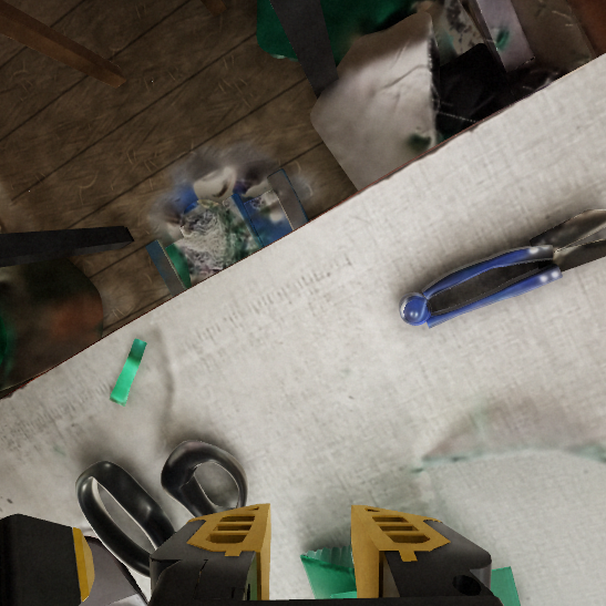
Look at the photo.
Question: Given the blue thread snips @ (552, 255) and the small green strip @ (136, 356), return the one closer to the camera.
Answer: the blue thread snips

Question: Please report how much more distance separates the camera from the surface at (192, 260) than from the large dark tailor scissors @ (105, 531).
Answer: 70.8 centimeters

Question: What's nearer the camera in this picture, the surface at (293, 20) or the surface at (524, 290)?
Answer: the surface at (524, 290)

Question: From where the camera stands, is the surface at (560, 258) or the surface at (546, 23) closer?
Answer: the surface at (560, 258)

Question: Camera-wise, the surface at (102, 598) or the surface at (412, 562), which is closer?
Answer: the surface at (412, 562)

